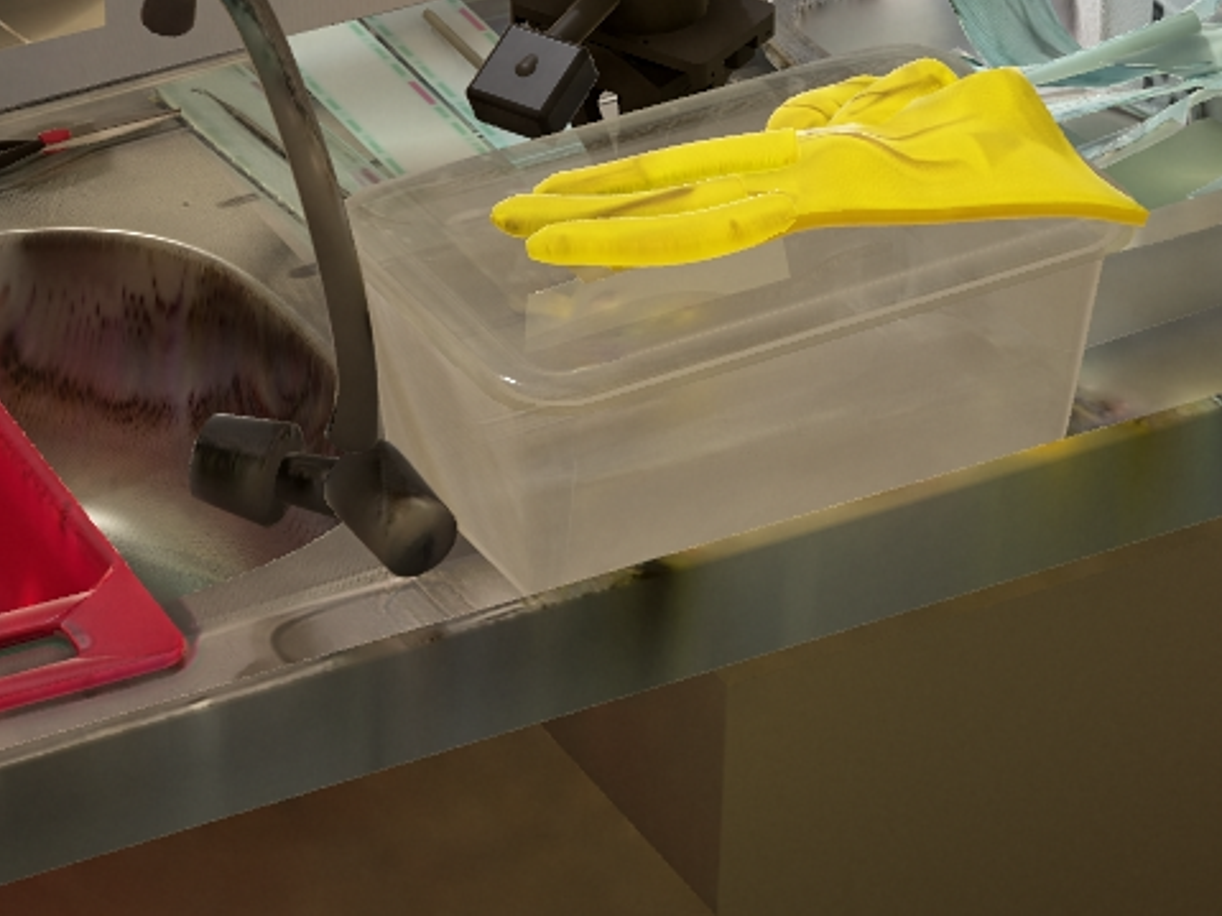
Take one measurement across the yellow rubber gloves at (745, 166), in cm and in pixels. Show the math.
Real span ≈ 23.0 cm
Opposite edges: (538, 184), (1066, 140)
Apparent span = √((1066 − 538)² + (184 − 140)²) = 530 px
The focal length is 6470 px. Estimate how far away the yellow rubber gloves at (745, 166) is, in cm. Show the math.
Depth = focal length × real span ÷ apparent span = 6470 × 23.0 ÷ 530 = 280.8 cm
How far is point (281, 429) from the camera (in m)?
2.553
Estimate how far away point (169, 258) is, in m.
2.869
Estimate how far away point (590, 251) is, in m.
2.568
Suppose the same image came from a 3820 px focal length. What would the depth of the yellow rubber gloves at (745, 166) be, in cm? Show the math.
Depth = focal length × real span ÷ apparent span = 3820 × 23.0 ÷ 530 = 165.8 cm
